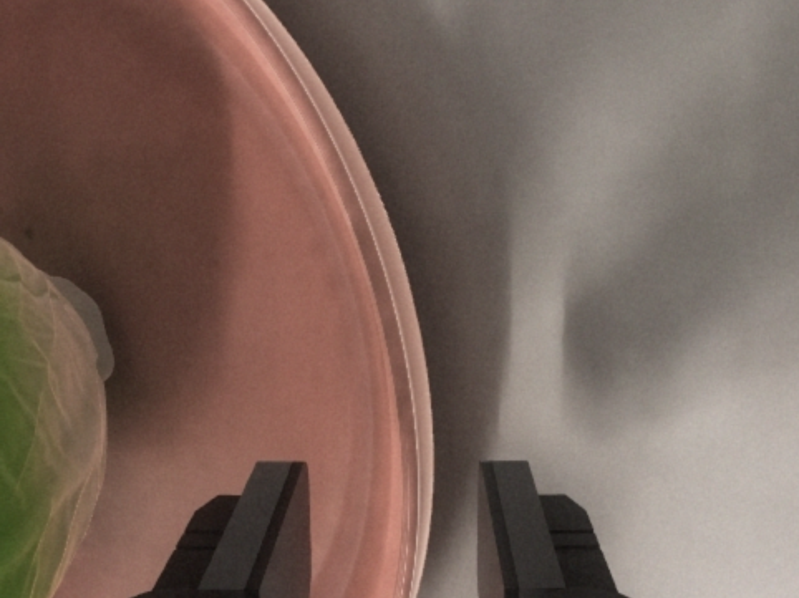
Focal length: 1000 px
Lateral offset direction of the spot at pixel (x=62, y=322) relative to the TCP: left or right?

left

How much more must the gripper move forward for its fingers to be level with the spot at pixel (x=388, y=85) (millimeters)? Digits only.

45

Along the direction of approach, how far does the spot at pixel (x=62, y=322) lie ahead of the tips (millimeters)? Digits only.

49

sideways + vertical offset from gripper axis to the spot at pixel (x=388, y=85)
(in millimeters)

left 1, up 61

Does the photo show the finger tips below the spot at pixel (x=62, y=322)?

yes

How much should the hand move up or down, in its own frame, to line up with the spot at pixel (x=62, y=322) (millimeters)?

up 18

